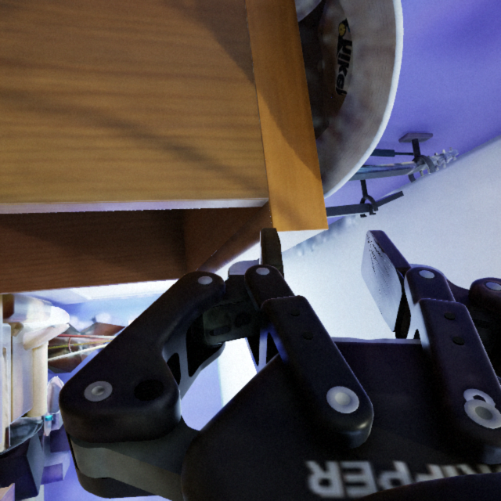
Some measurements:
Along the tool axis, pixel (8,75) sits beyond the tool tip by 4.4cm.
To center pixel (8,75) on the tool axis, the gripper moves 14.4cm left and 6.9cm up.
The gripper's remaining advance to be level with pixel (37,109) is 3.8cm.
Aiming the tool tip at pixel (37,109) without moving forward requires 13.1cm left and 5.4cm up.
Distance from the claw tips to pixel (120,276) is estimated at 40.6cm.
